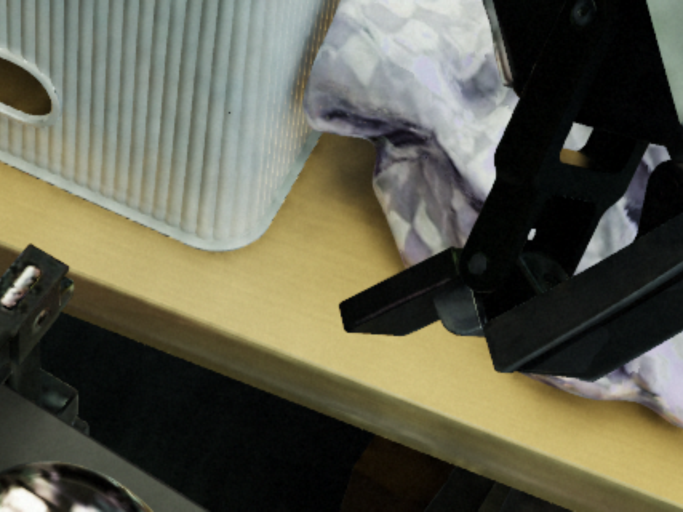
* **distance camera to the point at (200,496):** 150.1 cm
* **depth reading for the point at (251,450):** 153.2 cm
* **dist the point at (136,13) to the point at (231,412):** 91.4 cm
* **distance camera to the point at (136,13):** 66.4 cm
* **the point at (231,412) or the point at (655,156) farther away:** the point at (231,412)
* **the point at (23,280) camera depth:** 56.8 cm
